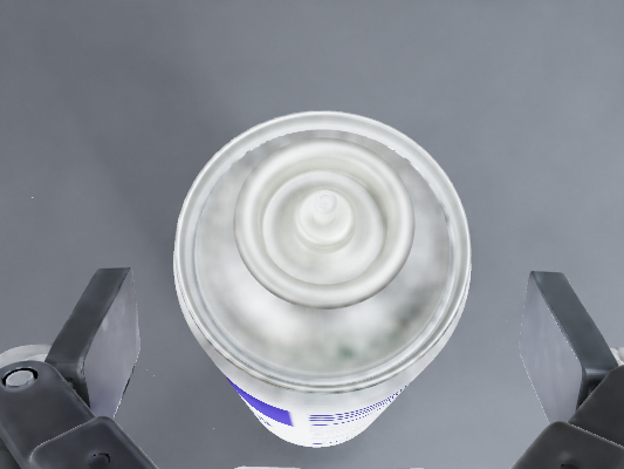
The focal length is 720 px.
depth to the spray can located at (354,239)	130 mm.
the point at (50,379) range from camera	116 mm.
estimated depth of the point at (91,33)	351 mm.
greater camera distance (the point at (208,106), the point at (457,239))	The point at (208,106).
